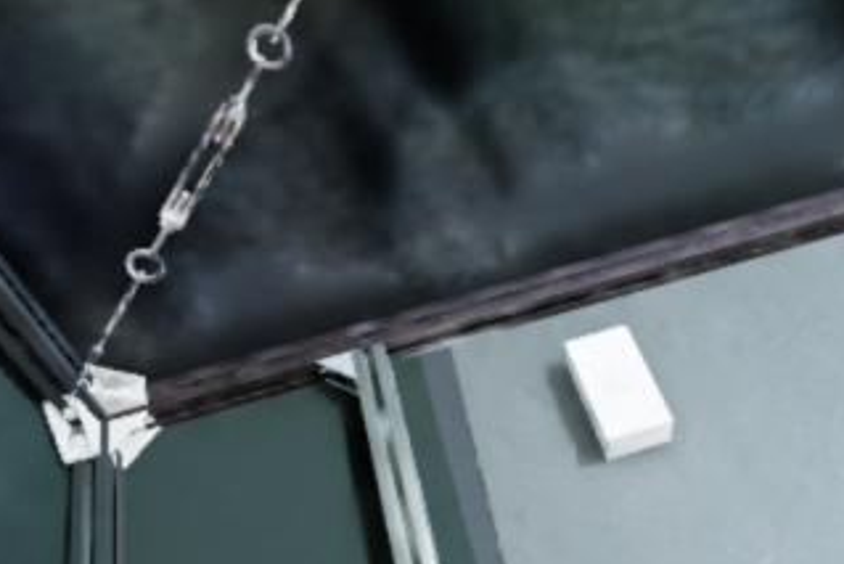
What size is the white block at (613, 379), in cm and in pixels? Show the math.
True size ≈ 7.1 cm
Edge pixels: (594, 334), (643, 447)
Apparent size = √((643 - 594)² + (447 - 334)²) = 123 px
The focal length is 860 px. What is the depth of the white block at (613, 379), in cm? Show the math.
Depth = focal length × true size / apparent size = 860 × 7.1 / 123 = 49.6 cm
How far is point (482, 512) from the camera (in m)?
0.450
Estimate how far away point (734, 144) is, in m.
0.486
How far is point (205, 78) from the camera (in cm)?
37.6
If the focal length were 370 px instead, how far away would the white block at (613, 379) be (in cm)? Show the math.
Depth = focal length × true size / apparent size = 370 × 7.1 / 123 = 21.4 cm
